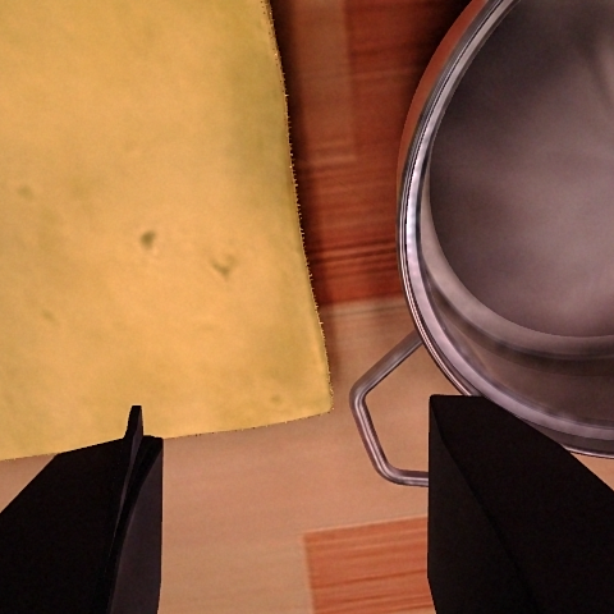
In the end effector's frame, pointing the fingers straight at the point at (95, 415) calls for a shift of 3.6 centimeters to the left and 3.3 centimeters down.
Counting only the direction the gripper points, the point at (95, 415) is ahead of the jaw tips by 6.1 centimeters.
